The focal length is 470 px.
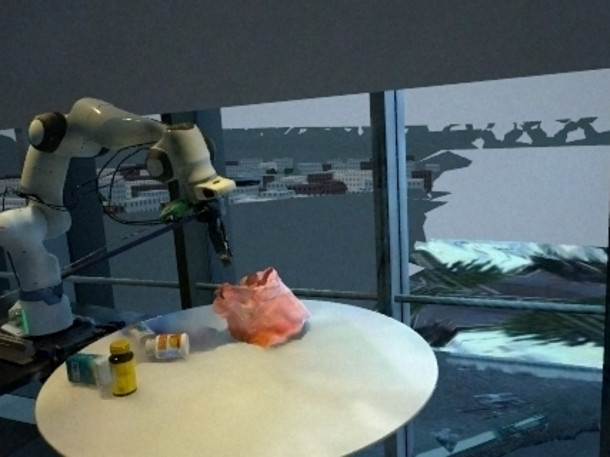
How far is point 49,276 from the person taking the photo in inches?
58.18

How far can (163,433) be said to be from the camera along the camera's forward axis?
85.3 cm

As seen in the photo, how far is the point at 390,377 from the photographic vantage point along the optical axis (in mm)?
1017

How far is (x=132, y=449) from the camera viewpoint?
812 mm

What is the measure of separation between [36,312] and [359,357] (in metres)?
1.010

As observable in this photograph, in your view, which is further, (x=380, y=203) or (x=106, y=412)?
(x=380, y=203)

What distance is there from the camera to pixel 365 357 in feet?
3.683

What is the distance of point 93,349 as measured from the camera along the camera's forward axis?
1251 mm

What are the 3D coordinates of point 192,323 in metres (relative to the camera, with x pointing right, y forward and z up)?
(-0.334, 1.410, -0.283)

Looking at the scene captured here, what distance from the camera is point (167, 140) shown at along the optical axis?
3.531 feet

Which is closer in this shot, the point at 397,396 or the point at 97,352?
the point at 397,396

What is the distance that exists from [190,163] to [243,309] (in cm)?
39.1

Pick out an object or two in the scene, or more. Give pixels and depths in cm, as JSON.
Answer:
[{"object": "teal mint box", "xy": [86, 373], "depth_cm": 103.9}]

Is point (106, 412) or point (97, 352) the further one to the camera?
point (97, 352)

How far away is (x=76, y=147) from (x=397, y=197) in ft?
4.115

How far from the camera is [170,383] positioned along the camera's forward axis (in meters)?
1.041

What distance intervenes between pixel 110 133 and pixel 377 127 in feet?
3.297

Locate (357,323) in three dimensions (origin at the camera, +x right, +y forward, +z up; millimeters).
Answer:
(154, 1350, -275)
